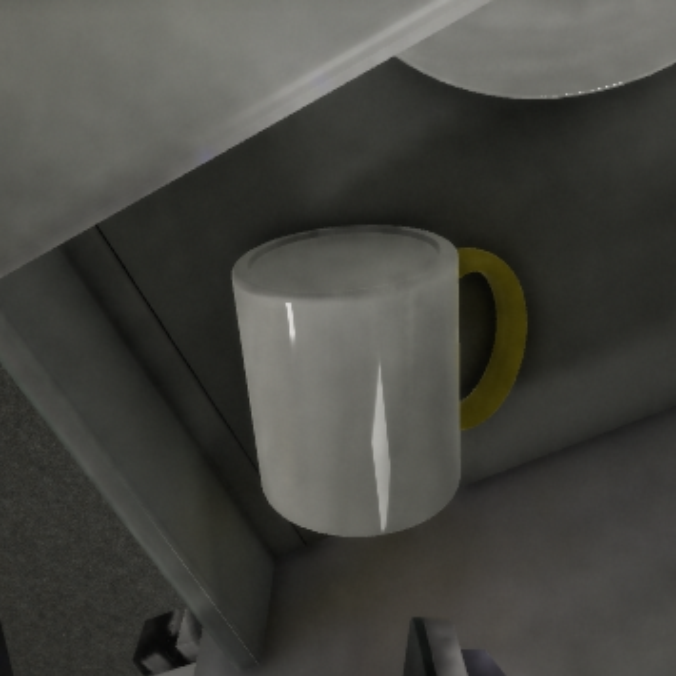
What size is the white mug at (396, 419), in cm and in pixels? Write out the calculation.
True span ~ 11.9 cm
Edges: (369, 224), (412, 527)
Span in pixels = sqrt((412 - 369)**2 + (527 - 224)**2) = 306 px
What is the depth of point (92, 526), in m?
1.279
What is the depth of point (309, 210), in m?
0.294
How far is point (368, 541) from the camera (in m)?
0.350
